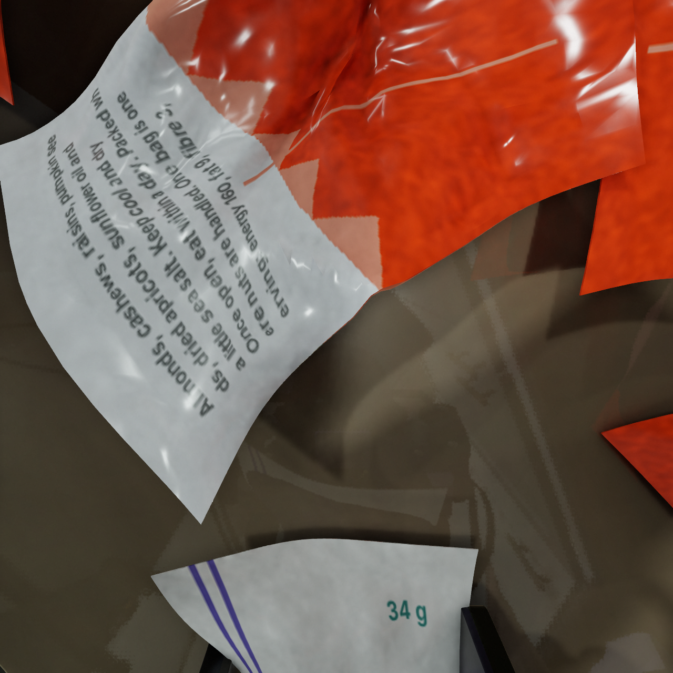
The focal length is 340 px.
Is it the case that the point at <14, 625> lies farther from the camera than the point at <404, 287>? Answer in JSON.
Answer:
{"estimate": true}
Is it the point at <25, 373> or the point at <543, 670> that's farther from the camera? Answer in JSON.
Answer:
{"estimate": "point at <543, 670>"}
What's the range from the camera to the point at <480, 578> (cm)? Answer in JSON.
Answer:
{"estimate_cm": 10}
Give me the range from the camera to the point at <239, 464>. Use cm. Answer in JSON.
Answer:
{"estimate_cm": 10}
